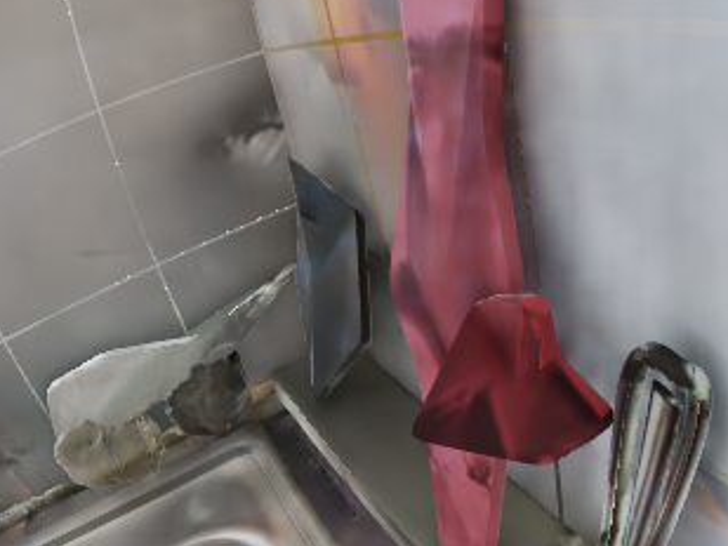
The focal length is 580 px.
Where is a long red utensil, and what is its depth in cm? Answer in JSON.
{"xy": [488, 333], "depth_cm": 19.9}
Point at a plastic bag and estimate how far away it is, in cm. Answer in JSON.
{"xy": [137, 368], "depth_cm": 40.3}
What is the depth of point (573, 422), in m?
0.194
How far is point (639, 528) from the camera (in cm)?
18.5
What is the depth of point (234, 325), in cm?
42.9
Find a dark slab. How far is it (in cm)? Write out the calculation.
Location: (323, 215)
Edges: (326, 183), (340, 378)
Span in pixels = sqrt((340 - 326)**2 + (378 - 183)**2) = 196 px
Physical span ~ 13.2 cm
Distance from the camera = focal length * physical span / span in pixels = 580 * 13.2 / 196 = 39.1 cm
